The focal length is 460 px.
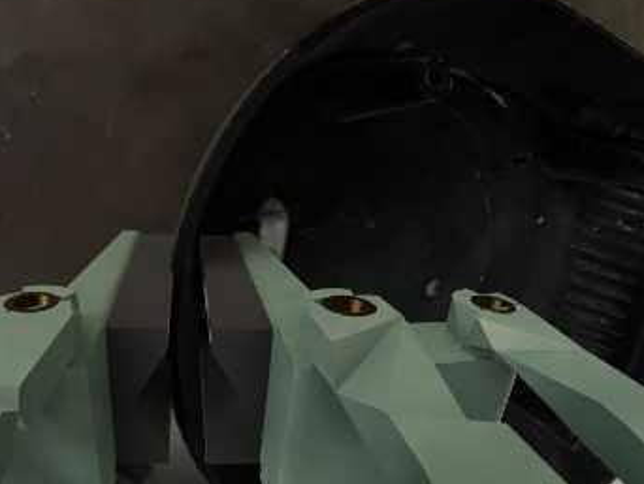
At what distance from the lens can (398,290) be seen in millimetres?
160

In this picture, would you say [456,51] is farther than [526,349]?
Yes

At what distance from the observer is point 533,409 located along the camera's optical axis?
0.521ft

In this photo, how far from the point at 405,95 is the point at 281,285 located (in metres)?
0.051

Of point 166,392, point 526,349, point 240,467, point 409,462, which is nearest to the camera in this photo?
point 409,462

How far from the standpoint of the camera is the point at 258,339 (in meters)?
0.055

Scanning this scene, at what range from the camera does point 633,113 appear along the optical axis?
0.466 ft

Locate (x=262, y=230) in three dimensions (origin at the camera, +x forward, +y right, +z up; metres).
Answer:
(0.140, -0.018, 0.003)

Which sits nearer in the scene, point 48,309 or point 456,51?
point 48,309

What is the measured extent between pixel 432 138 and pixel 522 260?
0.067 meters

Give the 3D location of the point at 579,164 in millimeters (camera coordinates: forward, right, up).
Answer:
(151, 95, 28)

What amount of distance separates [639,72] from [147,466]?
120.0 centimetres

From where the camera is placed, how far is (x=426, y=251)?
0.523 feet

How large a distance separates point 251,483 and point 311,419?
7.5 centimetres

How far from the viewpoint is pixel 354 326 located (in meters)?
0.044

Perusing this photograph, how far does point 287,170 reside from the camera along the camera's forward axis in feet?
0.454

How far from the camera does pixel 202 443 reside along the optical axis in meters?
0.089

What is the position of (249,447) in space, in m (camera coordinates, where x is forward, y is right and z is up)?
(0.058, -0.009, -0.028)

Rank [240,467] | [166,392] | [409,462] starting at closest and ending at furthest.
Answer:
[409,462] → [166,392] → [240,467]

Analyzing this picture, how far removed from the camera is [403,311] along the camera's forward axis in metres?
0.163

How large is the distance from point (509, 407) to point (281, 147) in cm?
14.6

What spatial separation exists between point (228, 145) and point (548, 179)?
14.7cm

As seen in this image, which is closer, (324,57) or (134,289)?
(134,289)
